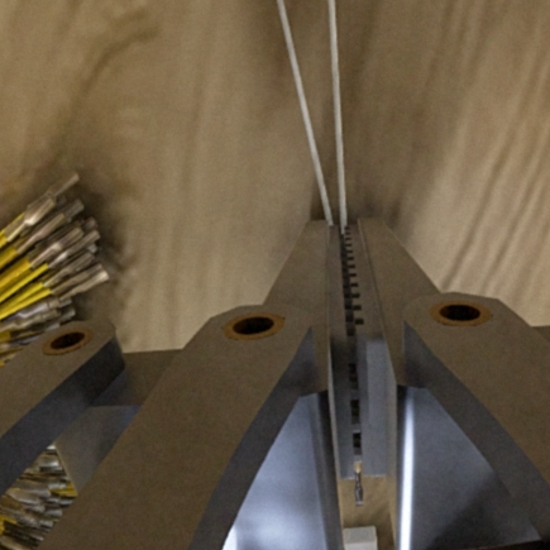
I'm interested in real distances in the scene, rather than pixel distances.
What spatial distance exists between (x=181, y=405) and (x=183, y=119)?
82 mm

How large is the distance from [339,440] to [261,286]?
0.060 metres

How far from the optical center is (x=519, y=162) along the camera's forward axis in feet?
0.327

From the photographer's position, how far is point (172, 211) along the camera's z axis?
111 mm

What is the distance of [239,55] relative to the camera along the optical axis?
9.9 centimetres

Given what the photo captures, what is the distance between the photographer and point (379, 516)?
0.448 feet

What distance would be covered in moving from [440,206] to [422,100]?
0.024 meters

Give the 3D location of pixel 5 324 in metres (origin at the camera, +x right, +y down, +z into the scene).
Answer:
(-0.064, 0.009, 0.107)

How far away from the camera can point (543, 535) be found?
0.076ft

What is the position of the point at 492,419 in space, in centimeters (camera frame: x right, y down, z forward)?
(1.4, 0.9, 3.0)

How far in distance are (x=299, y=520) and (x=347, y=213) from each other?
73mm

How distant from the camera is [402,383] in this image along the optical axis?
4.3cm

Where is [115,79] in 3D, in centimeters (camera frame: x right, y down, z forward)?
(-3.6, -4.4, 10.2)

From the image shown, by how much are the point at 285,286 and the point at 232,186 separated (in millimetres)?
45

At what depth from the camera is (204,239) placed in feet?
0.370

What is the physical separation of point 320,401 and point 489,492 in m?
0.021

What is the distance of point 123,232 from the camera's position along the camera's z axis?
11.4 centimetres

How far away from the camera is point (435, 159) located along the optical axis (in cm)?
10.2
